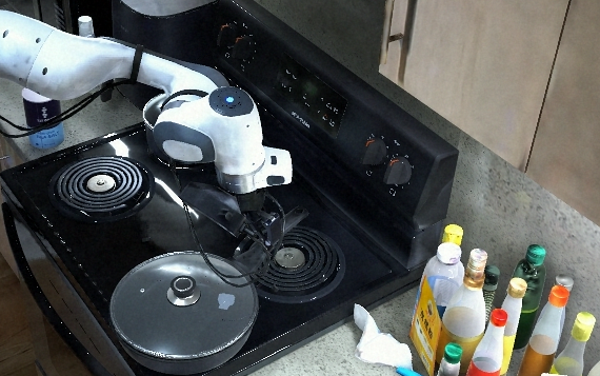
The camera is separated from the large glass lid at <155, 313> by 1.59 m.
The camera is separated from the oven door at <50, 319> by 1.78 m.
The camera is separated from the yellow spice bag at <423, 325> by 1.68 m.
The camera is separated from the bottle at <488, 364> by 1.53 m.
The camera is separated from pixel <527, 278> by 1.64 m.
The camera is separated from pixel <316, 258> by 1.83 m.
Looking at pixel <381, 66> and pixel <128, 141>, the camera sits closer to pixel <381, 66>.
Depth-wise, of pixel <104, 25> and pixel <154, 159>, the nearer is pixel <154, 159>.
